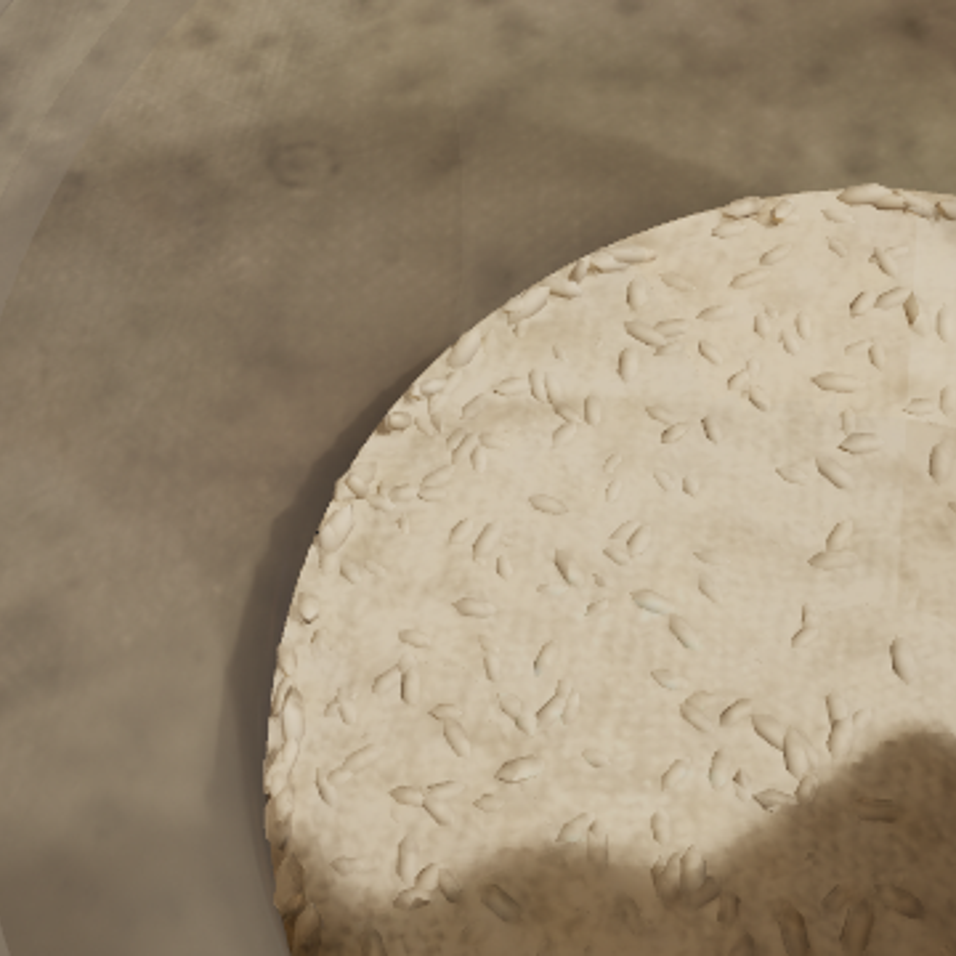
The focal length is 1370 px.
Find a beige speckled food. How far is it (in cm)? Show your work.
Position in the image: (795, 290)
Opposite edges: (656, 294), (915, 302)
Apparent size = sqrt((915 - 656)^2 + (302 - 294)^2) = 259 px
Real size: about 2.4 cm
Depth = focal length * real size / apparent size = 1370 * 2.4 / 259 = 12.7 cm
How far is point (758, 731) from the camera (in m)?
0.116
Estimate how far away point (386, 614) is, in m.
0.128
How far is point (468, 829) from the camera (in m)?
0.118
